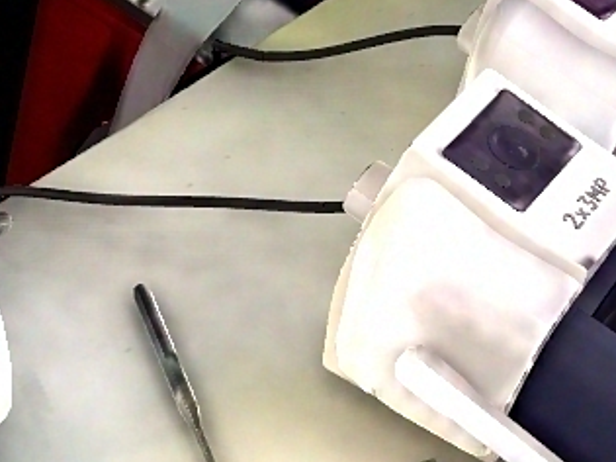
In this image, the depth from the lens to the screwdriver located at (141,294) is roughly 107.6 centimetres.
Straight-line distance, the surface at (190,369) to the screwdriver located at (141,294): 4.5 centimetres.
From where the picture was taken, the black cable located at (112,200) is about 109.9 centimetres away.
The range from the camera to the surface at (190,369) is 105.5 centimetres.
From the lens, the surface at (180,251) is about 111.5 centimetres away.
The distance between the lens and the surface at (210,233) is 112.7 centimetres.
